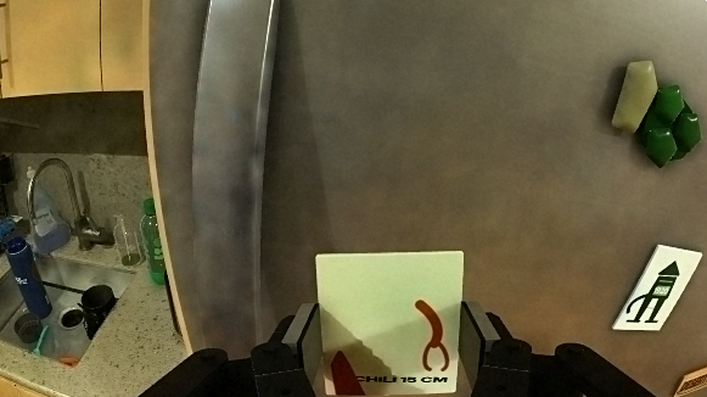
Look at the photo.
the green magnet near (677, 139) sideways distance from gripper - 7.0 inches to the right
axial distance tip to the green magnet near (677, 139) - 2.3 inches
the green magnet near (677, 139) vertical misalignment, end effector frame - 3.4 inches up
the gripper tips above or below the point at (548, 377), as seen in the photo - above
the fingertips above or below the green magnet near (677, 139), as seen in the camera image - below
